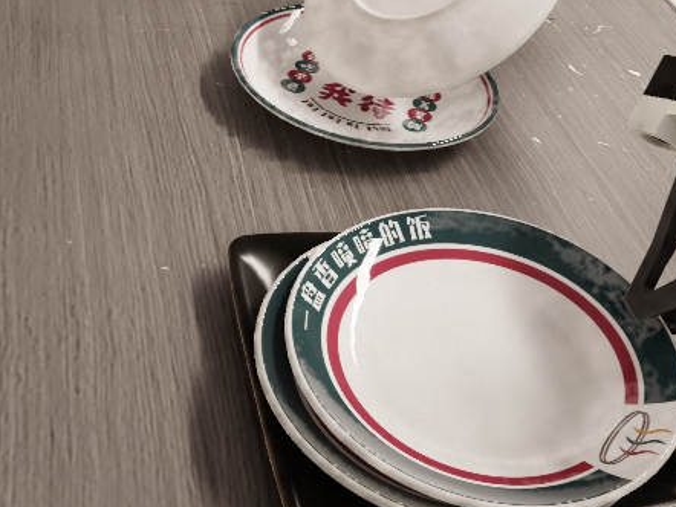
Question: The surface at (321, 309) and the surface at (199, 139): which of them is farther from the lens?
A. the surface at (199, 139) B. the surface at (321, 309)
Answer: A

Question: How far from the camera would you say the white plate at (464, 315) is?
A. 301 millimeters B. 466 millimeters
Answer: B

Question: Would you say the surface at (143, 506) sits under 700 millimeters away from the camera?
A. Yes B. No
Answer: A

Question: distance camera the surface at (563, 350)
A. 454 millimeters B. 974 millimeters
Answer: A

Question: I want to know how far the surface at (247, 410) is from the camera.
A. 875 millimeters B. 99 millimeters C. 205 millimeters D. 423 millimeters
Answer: D

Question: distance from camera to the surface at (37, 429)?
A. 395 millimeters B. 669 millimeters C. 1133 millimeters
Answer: A

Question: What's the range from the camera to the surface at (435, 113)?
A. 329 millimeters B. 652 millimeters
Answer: B

